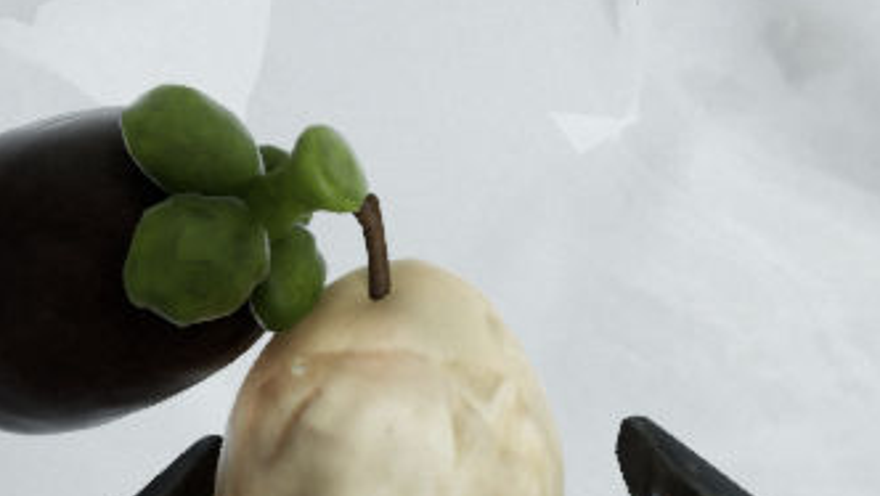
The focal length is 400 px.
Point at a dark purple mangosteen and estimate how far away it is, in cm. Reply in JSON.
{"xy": [139, 266], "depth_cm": 5.0}
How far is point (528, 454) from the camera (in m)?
0.065
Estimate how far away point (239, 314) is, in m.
0.066
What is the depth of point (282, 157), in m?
0.074
